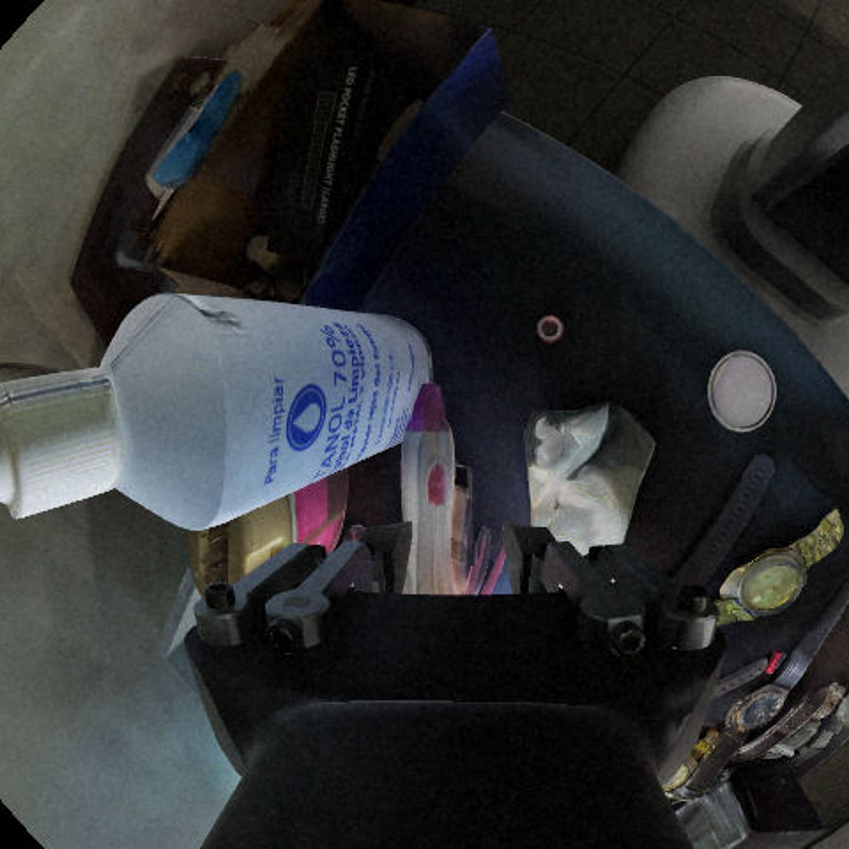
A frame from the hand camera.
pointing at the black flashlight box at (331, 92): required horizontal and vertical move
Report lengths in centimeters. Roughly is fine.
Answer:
Centering the claw on the black flashlight box at (331, 92) means moving it 11 cm left and 32 cm up.
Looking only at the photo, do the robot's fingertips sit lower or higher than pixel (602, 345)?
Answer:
The robot's fingertips are lower in the photo.
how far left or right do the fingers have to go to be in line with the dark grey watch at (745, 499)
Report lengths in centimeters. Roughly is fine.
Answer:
Relative to the jaws, the side-to-side position of the dark grey watch at (745, 499) is 16 cm right.
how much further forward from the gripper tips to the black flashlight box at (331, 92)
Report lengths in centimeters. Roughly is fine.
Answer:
Moving straight along its axis, the tool tip reaches the level of the black flashlight box at (331, 92) after 9 cm.
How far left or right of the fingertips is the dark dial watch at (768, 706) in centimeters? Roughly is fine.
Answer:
The lateral shift required before the jaws line up with the dark dial watch at (768, 706) is 22 cm right.
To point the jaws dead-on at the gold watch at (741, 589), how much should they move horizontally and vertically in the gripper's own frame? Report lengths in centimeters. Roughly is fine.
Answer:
To center the gold watch at (741, 589) on the tool axis, the gripper moves 17 cm right and 5 cm down.
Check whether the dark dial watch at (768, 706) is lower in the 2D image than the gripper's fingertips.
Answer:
Yep.
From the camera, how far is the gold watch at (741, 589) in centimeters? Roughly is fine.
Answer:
From the viewpoint of this photo, the gold watch at (741, 589) is 19 cm away.
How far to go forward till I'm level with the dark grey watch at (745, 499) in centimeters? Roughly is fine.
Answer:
Only counting the approach direction, the dark grey watch at (745, 499) is forward of the fingertip plane by 2 cm.
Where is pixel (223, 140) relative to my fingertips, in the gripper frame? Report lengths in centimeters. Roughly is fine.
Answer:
The hand-frame displacement from the fingertips to pixel (223, 140) is 22 cm left, 31 cm up and 12 cm forward.
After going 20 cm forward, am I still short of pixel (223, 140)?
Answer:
nope
